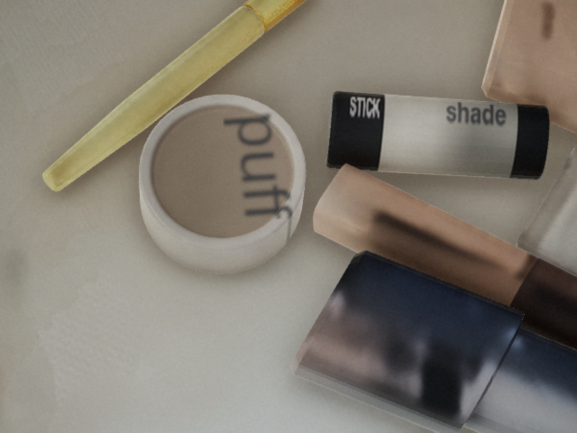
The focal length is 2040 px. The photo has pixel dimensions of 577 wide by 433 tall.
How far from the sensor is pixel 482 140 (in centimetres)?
57.8

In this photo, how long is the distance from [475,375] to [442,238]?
1.81 inches

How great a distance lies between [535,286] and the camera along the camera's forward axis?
1.840ft

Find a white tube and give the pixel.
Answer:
(414, 126)

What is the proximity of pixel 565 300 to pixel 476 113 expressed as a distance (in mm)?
60

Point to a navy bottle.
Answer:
(439,334)

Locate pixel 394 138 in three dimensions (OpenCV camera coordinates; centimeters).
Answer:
(3.0, -2.2, 57.7)

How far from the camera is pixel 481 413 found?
1.769 feet

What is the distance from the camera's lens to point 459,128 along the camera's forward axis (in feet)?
1.89

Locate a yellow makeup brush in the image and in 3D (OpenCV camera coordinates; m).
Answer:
[105,136], at (-0.052, -0.023, 0.585)

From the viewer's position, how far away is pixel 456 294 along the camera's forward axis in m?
0.55

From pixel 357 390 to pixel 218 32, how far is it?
121 millimetres

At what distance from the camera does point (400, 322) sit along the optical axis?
21.40 inches

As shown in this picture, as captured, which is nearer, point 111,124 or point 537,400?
point 537,400

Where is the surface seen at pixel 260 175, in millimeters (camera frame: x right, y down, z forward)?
(-8, -12, 574)

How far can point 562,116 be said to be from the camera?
1.940 feet

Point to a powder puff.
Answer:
(216, 192)

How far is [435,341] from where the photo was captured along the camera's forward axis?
542 millimetres

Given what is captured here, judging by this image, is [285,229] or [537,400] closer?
[537,400]

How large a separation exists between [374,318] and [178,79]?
3.93 inches

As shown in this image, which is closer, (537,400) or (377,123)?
(537,400)
